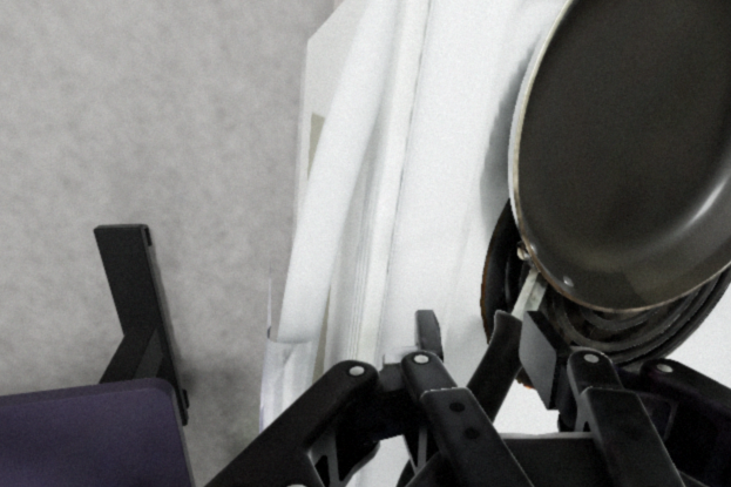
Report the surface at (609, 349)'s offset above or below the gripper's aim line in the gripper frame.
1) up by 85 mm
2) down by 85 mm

2)

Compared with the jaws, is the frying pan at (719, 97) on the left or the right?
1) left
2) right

2)

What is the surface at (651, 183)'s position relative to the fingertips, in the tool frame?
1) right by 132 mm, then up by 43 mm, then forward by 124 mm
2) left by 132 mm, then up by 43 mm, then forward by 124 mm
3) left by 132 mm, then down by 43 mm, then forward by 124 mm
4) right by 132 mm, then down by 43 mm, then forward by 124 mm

1)

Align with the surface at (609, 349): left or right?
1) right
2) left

1)

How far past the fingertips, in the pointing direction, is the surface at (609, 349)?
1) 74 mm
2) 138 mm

2)

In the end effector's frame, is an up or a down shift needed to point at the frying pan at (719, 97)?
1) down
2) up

2)

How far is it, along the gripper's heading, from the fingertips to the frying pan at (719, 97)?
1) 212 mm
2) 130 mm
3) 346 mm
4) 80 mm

2)

